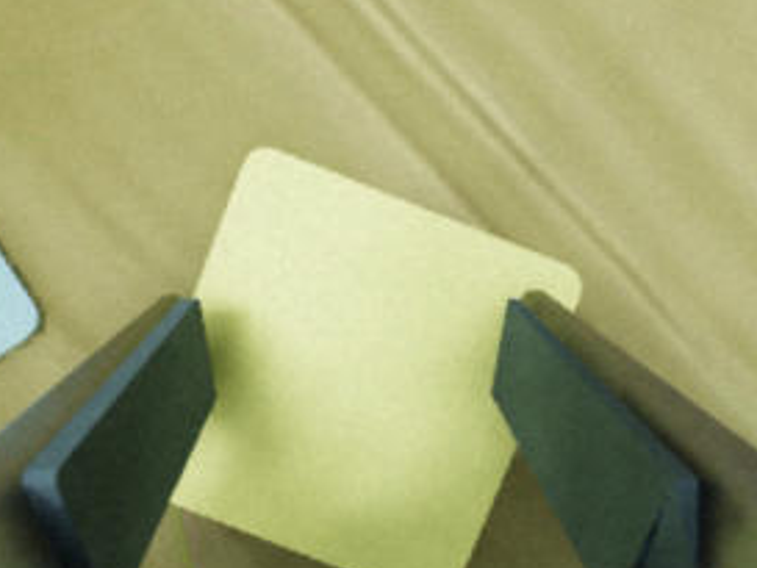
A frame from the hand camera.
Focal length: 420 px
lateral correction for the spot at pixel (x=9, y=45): left
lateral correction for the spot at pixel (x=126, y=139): left
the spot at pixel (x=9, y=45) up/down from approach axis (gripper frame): 5.2 cm up
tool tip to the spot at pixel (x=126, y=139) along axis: 2.8 cm
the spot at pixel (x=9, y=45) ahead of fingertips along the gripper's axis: 3.6 cm
